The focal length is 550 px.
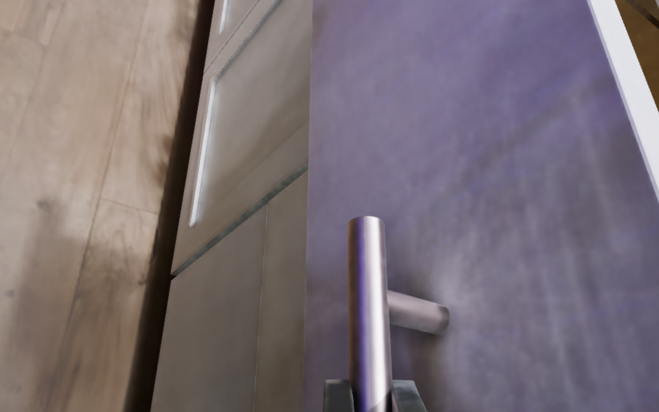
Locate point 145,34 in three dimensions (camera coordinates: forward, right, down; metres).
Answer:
(1.192, -0.399, -0.372)

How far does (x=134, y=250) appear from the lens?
0.986 metres

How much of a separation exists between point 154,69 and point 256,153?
55.7 centimetres

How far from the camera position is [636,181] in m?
0.138

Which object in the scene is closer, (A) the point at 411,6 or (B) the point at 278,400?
(A) the point at 411,6

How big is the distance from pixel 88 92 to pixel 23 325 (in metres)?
0.449

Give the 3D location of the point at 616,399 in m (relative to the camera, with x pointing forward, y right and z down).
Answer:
(0.128, 0.066, 0.044)

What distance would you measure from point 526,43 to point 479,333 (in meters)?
0.096

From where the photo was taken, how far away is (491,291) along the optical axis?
0.547 feet

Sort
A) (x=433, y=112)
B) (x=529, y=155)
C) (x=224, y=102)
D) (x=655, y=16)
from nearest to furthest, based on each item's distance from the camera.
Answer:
1. (x=529, y=155)
2. (x=433, y=112)
3. (x=655, y=16)
4. (x=224, y=102)

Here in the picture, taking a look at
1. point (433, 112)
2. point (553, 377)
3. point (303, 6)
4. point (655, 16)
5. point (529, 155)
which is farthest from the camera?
point (303, 6)

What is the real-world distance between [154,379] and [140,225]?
0.270 metres

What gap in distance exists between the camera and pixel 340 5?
313 mm

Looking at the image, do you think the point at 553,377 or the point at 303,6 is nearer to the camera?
the point at 553,377

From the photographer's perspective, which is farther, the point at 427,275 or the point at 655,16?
the point at 655,16

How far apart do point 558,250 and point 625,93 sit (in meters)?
0.046

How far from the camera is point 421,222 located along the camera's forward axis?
0.661 feet

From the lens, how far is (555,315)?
0.481 ft

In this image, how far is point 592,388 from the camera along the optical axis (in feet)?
0.438

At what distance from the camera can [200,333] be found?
70.3 cm

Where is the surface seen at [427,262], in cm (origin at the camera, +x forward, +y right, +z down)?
(19.3, 3.4, 2.0)

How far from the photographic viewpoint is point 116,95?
1089mm

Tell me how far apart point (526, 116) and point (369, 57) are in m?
0.113
